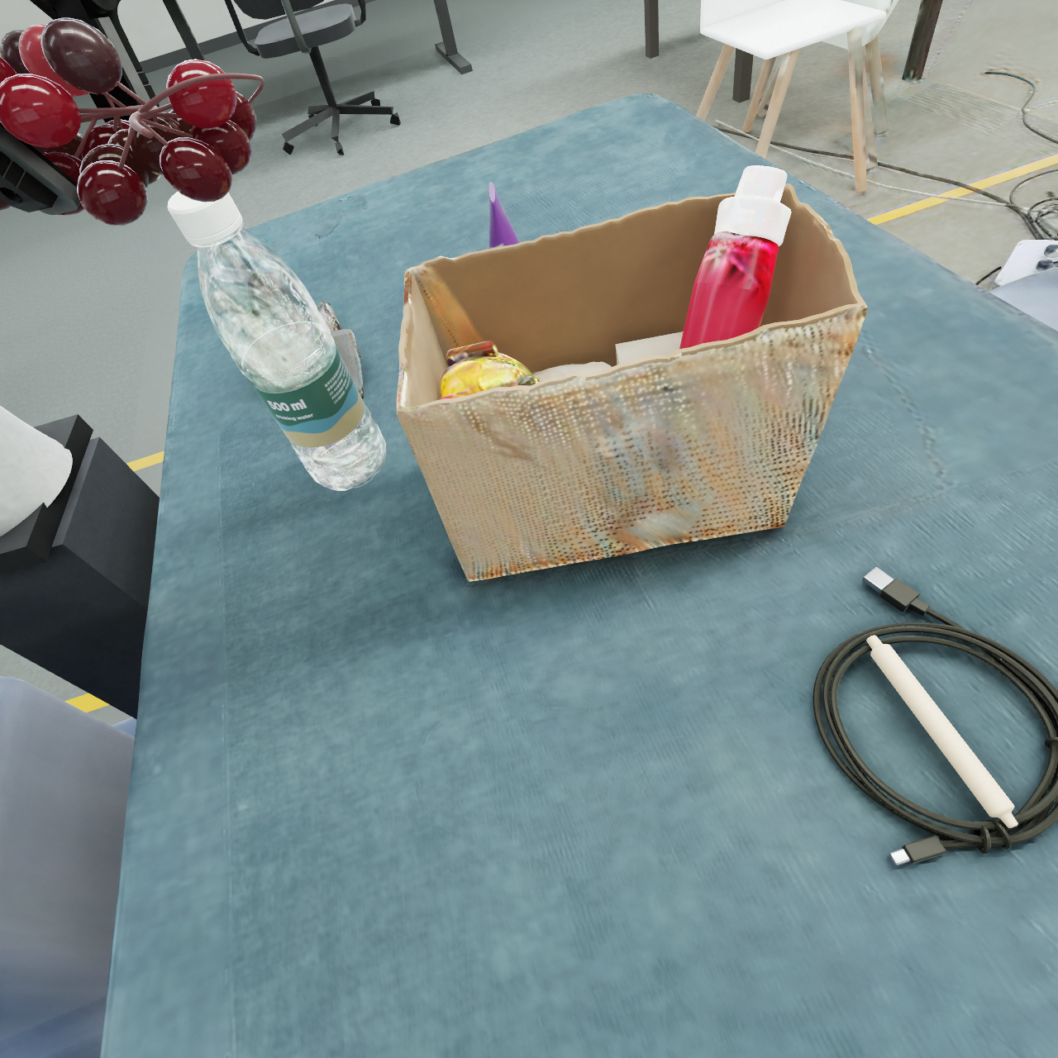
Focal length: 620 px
Before I go further, how long is the water bottle at (x=336, y=459) in inches?
Around 8 inches
Exceeds 1 inch in width: the water bottle at (x=336, y=459)? Reply YES or NO.
YES
dist the black cable at (x=924, y=846) to the grapes at (x=50, y=111) in inches?
Around 17 inches
